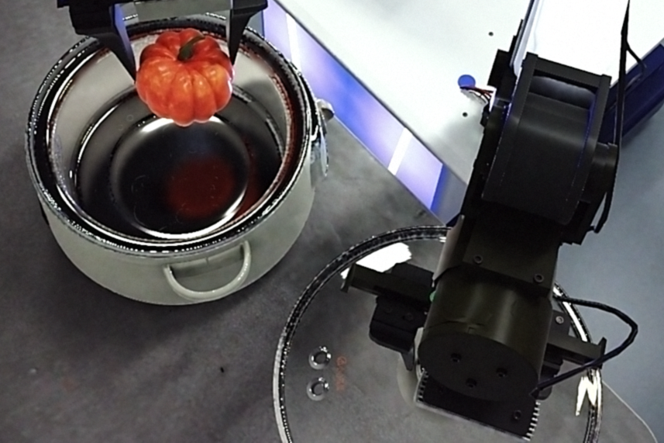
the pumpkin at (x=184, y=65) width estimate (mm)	76
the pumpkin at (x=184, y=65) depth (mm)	837
